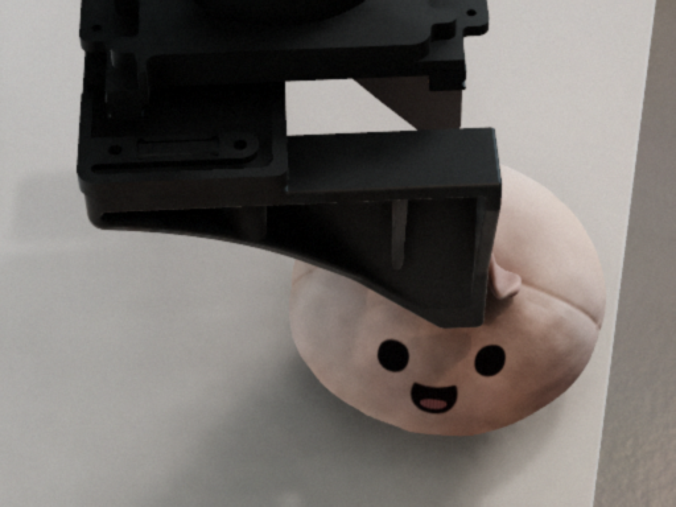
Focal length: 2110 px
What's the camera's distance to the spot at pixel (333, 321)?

596mm

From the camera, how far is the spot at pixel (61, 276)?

673mm

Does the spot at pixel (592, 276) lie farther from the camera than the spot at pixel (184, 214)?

Yes

